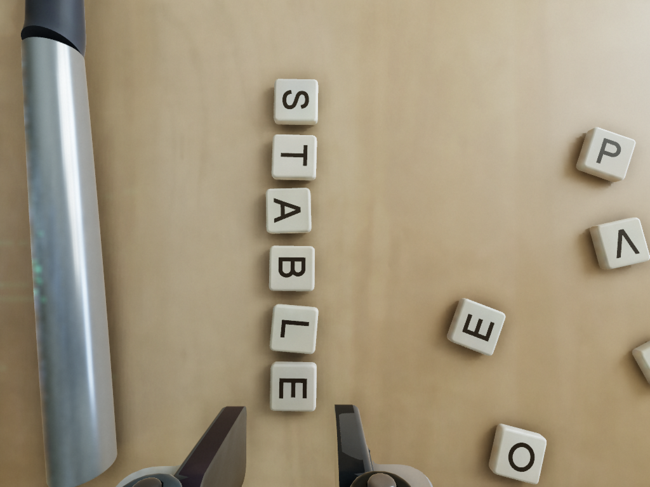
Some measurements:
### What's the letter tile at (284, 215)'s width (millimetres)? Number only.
19

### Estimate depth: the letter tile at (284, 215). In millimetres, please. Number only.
138

